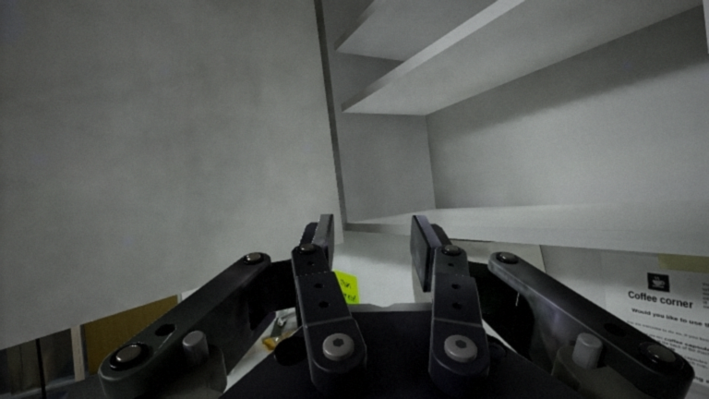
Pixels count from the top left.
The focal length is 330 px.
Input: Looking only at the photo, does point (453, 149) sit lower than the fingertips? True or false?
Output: False.
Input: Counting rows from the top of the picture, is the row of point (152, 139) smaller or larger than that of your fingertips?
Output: The row number is smaller for point (152, 139).
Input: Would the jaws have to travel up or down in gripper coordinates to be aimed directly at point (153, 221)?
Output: In the gripper frame, pointing straight at point (153, 221) requires the gripper to move down.
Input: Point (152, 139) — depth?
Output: 39.9 cm from the camera.
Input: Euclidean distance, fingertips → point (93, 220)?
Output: About 33.0 cm straight-line.
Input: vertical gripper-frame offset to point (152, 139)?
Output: Go 1.0 cm up.
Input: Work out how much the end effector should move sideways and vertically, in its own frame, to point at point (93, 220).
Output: The gripper should go 28.3 cm left and 6.1 cm down.
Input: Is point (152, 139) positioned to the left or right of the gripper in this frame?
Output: It's left for point (152, 139).
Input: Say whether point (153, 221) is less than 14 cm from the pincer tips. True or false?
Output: false
